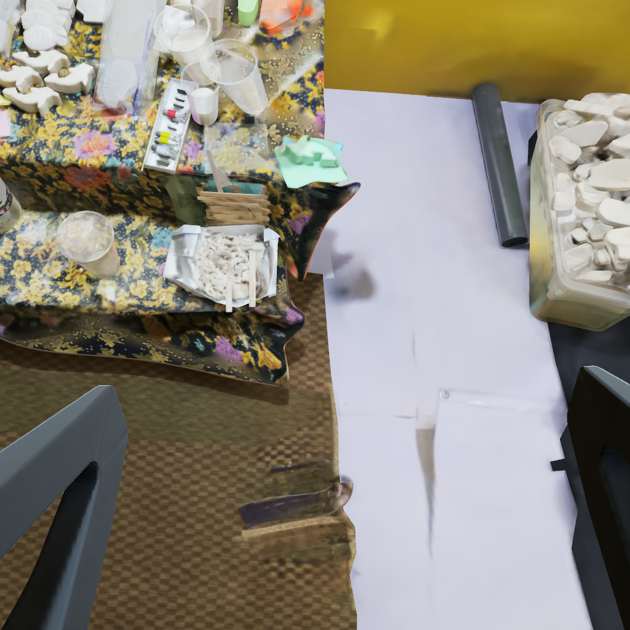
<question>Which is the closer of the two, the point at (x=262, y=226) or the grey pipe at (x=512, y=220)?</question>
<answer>The point at (x=262, y=226)</answer>
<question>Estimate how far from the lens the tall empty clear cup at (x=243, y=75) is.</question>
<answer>93 centimetres</answer>
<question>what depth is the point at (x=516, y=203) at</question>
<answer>124 centimetres</answer>
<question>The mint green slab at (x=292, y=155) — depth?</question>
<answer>93 centimetres</answer>
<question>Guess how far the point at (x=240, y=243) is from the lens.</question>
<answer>100 centimetres</answer>
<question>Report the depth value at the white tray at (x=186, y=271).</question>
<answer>99 centimetres</answer>
